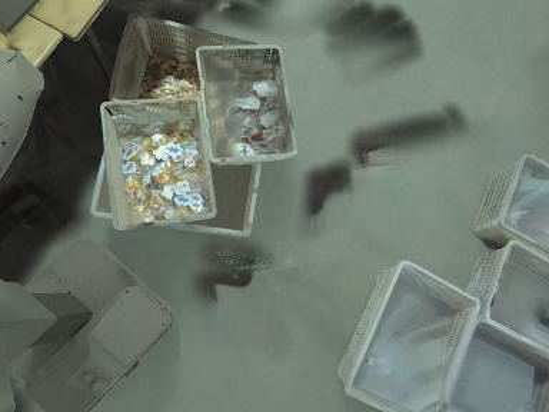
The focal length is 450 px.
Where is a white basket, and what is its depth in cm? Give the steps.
Position in the image: (112, 150)
Opposite edges: (150, 98), (165, 224)
Size in pixels = sqrt((165 - 150)^2 + (224 - 98)^2) = 127 px
Real size ≈ 47.7 cm
Depth = focal length * real size / size in pixels = 450 * 47.7 / 127 = 169.0 cm
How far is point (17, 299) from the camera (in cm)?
111.9
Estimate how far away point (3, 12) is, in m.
1.362
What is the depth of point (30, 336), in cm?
118.1
